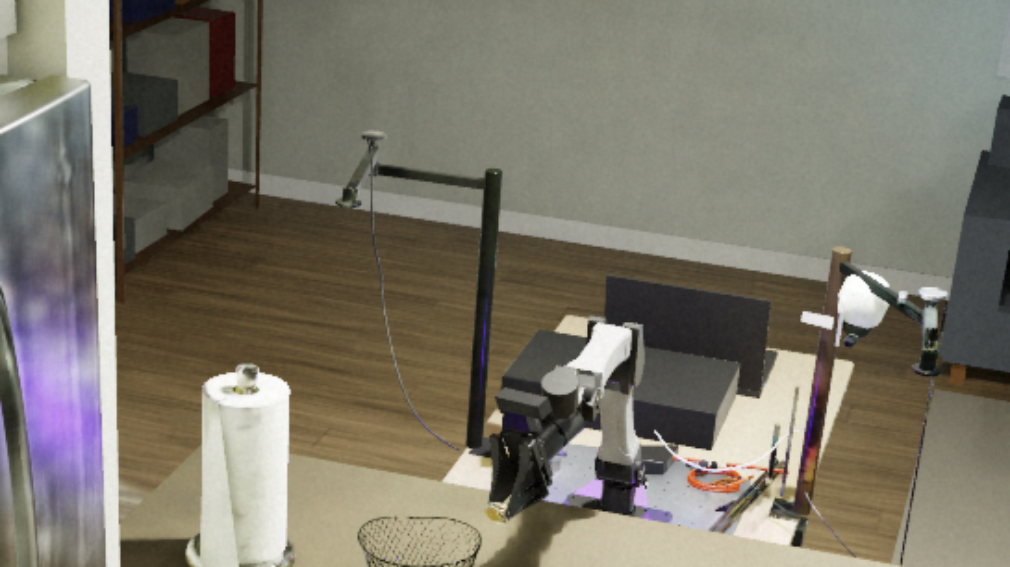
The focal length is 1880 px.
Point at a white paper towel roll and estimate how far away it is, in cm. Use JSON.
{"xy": [230, 428], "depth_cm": 297.2}
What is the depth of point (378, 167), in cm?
367.4
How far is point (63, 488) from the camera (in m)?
2.62
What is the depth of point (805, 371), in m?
4.33
